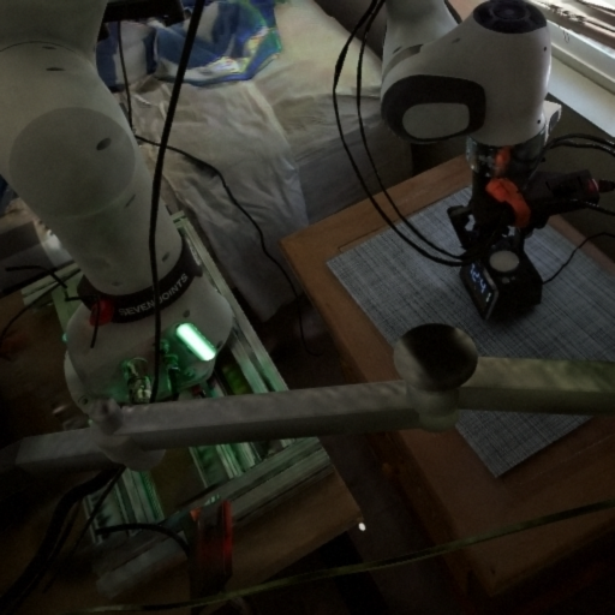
Tell me the distance between the camera and the small black box at column 503, row 274. I need it in centimetres. Use a full sentence.

From the lens, the small black box at column 503, row 274 is about 82.6 centimetres away.

How far does the camera sit from the spot at column 360, row 218? I need it in centimetres. Use a full sentence.

Seen from the camera, the spot at column 360, row 218 lies at a depth of 104.7 centimetres.

Find which of the spot at column 30, row 353 and the spot at column 85, row 549 lies farther from the camera. Use a full sentence.

Out of the spot at column 30, row 353 and the spot at column 85, row 549, the one further from the camera is the spot at column 30, row 353.

Depth ordering question: the spot at column 290, row 123 in front of the spot at column 503, row 577 relative to the camera?

No.

Estimate the distance between the camera and the spot at column 291, row 395. I need it in centimetres. Use a full sentence.

The spot at column 291, row 395 lies at roughly 32.8 centimetres from the camera.

Quick one: depth of the spot at column 284, row 298? I need it in centimetres. Use a full sentence.

The range from the camera to the spot at column 284, row 298 is 136.5 centimetres.

How far would I have to move to get from the spot at column 85, row 549 to the small black box at column 503, row 274 in a straight line? I need it in centimetres. Use a full sentence.

In the real scene, the spot at column 85, row 549 and the small black box at column 503, row 274 are separated by 63.7 centimetres, point to point.

